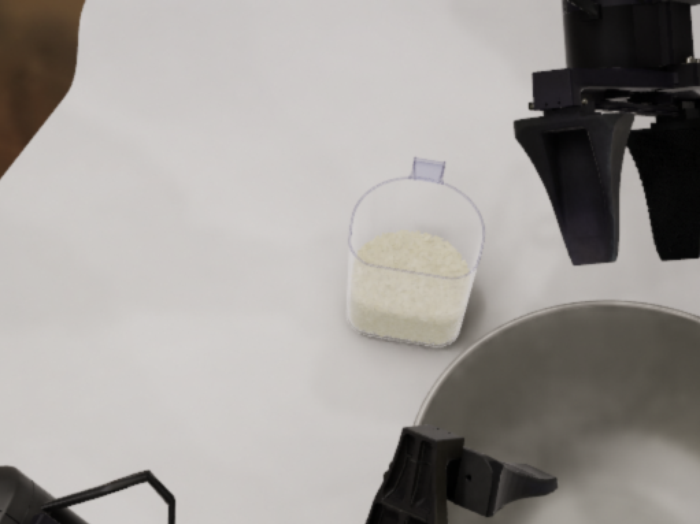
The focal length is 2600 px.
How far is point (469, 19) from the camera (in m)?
1.531
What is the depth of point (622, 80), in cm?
123.1
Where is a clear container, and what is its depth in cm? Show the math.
Location: (397, 301)
Endpoints: (398, 340), (429, 160)
Size in the image = sqrt((429 - 398)^2 + (340 - 160)^2) = 183 px
Real size ≈ 9.9 cm
Distance = focal length * real size / size in the image = 2600 * 9.9 / 183 = 140.7 cm
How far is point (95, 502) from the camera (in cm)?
134.9
